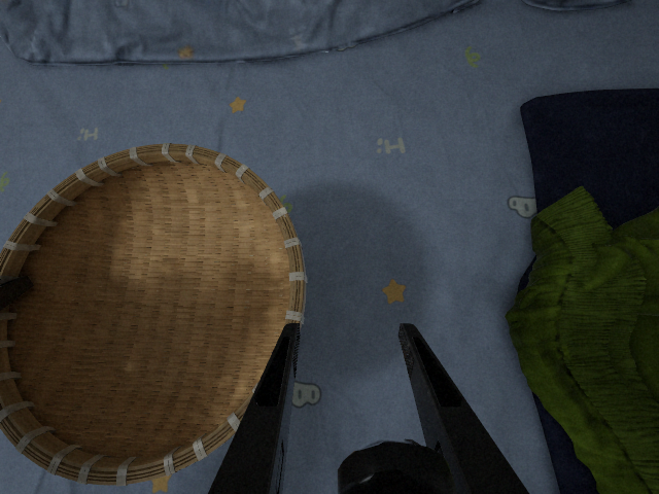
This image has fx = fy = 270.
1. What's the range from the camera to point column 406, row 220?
Close to 43.1 centimeters.
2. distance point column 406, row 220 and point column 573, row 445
I get 33.9 centimeters.
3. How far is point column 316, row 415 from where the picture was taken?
The camera is 38.4 centimeters from point column 316, row 415.
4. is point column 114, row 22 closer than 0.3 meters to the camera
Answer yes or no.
No.
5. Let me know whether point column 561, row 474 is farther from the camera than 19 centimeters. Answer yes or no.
Yes.
